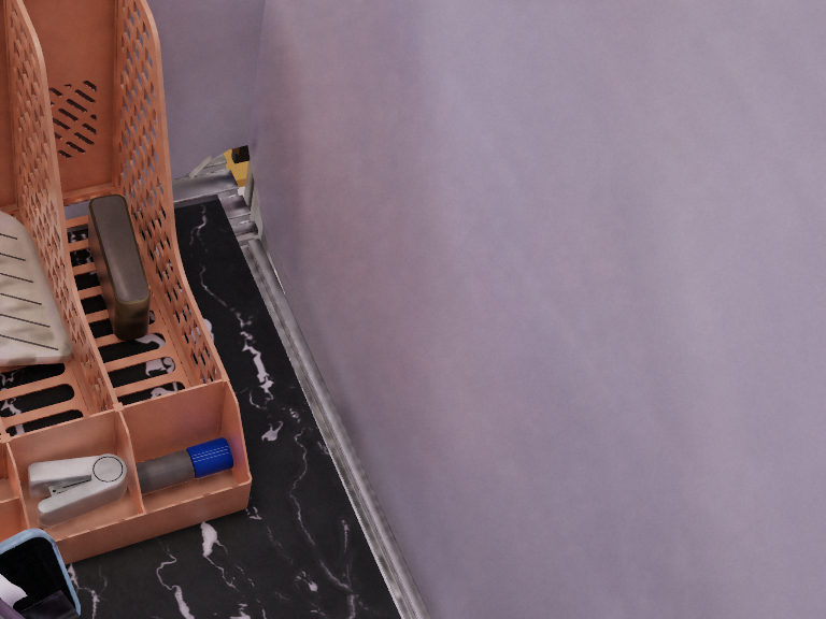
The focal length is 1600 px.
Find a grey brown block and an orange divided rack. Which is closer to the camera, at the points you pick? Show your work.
Grey brown block: at (127, 262), depth ~ 124.1 cm
Orange divided rack: at (27, 29), depth ~ 107.3 cm
Comparison: 107.3 < 124.1
Closer to the camera: orange divided rack
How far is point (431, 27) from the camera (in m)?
0.918
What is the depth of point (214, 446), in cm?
119.4
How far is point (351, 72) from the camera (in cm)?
108.2
